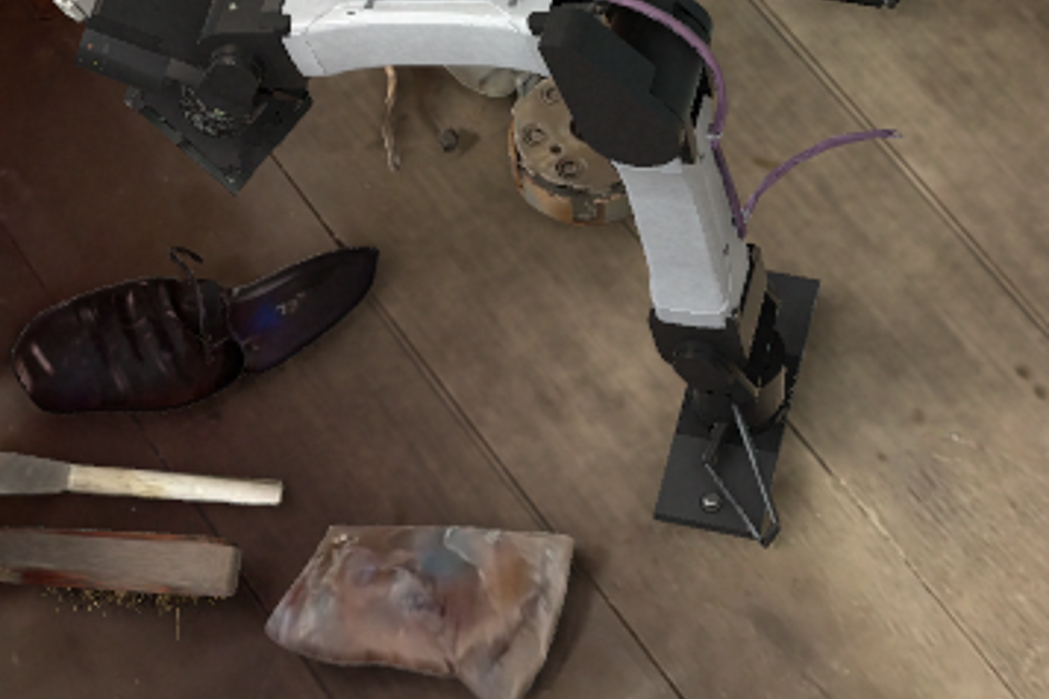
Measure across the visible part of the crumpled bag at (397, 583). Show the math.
Actual size ≈ 17.0 cm
Edge pixels: (314, 556), (552, 634)
Size in pixels = √((552 - 314)² + (634 - 556)²) = 250 px
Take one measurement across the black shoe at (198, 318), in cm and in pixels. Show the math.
Actual size ≈ 25.9 cm
Edge pixels: (29, 398), (352, 246)
Size in pixels = √((352 - 29)² + (398 - 246)²) = 357 px
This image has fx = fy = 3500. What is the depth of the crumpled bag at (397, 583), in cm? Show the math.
Depth = focal length × actual size / size in pixels = 3500 × 17.0 / 250 = 238.0 cm
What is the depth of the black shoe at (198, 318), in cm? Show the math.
Depth = focal length × actual size / size in pixels = 3500 × 25.9 / 357 = 253.9 cm
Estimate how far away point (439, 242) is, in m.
2.555
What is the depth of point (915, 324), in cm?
248.4
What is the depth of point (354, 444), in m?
2.477
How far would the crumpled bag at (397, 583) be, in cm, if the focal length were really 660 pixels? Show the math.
Depth = focal length × actual size / size in pixels = 660 × 17.0 / 250 = 44.9 cm
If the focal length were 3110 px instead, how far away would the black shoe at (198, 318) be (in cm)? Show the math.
Depth = focal length × actual size / size in pixels = 3110 × 25.9 / 357 = 225.6 cm
